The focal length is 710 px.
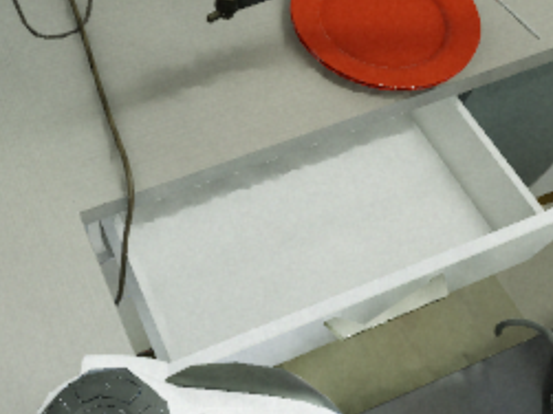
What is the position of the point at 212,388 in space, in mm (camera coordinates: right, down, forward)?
(-37, 99, 393)

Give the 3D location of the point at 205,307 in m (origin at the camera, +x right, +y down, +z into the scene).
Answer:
(-0.105, 0.143, 1.022)

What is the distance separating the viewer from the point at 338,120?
96.1cm

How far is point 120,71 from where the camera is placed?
0.94m

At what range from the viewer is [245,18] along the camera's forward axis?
101.9cm

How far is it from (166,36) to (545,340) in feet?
2.10

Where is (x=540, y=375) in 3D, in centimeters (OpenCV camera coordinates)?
(32.0, 20.8, 97.9)

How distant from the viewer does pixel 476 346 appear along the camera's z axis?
1.82 meters

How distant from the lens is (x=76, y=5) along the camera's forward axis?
96.3 cm

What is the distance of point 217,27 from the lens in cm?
100.3

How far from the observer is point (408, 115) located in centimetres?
124.3

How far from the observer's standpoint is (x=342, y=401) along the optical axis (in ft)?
5.58

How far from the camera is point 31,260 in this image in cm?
79.3
